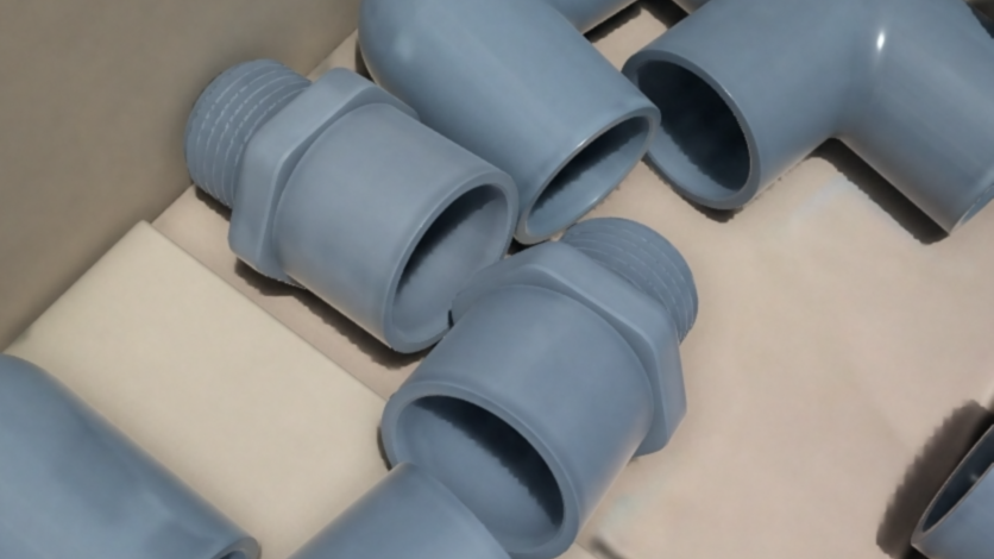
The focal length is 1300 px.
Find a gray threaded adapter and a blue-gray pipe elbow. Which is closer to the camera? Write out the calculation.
Gray threaded adapter: pixel (365, 244), depth ≈ 15.4 cm
Blue-gray pipe elbow: pixel (831, 44), depth ≈ 17.6 cm
Depths: 15.4 < 17.6
Closer to the camera: gray threaded adapter
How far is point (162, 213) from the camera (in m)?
0.19
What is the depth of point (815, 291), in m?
0.18
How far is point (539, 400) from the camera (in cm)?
14.0
